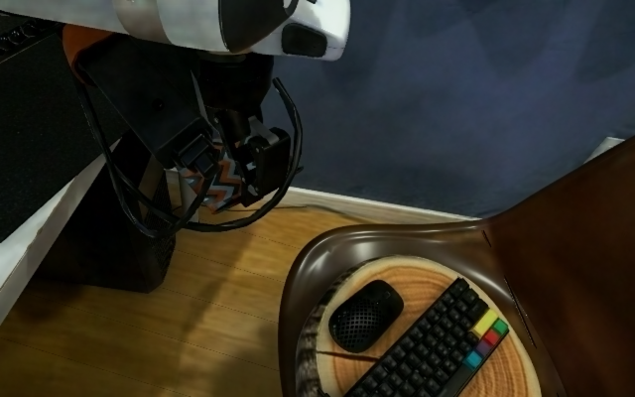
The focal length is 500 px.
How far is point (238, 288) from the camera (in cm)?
129.9
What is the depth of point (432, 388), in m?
0.632
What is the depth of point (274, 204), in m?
0.330
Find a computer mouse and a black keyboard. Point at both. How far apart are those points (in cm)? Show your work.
Computer mouse: pixel (347, 324), depth ≈ 66.6 cm
Black keyboard: pixel (458, 339), depth ≈ 68.0 cm
Offset across the image ≈ 15.3 cm
Depth offset = 68.0 − 66.6 = 1.4 cm
Straight-line distance = √(offset across the image² + depth offset²) = √(15.3² + 1.4²) = 15.4 cm
